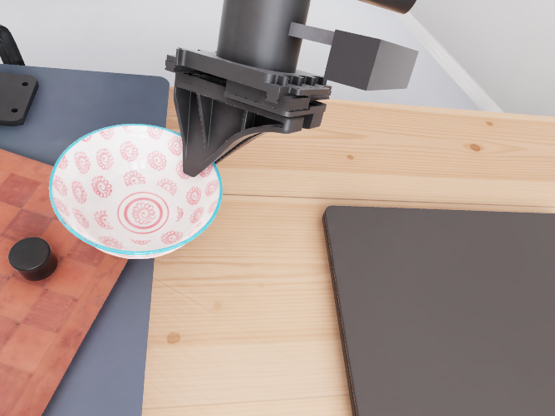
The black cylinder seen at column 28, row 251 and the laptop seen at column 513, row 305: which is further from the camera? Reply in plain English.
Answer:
Farther: the laptop
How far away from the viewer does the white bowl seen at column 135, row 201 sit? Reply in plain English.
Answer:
Somewhere near 33.7 centimeters.
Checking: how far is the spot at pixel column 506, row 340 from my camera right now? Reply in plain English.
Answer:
About 36.2 centimeters from the camera.
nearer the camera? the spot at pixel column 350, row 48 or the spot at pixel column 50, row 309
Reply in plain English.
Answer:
The spot at pixel column 350, row 48, I think.
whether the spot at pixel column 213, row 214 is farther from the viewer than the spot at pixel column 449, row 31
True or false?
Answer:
False.
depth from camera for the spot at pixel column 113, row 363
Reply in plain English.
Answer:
It's about 30.7 centimeters away.
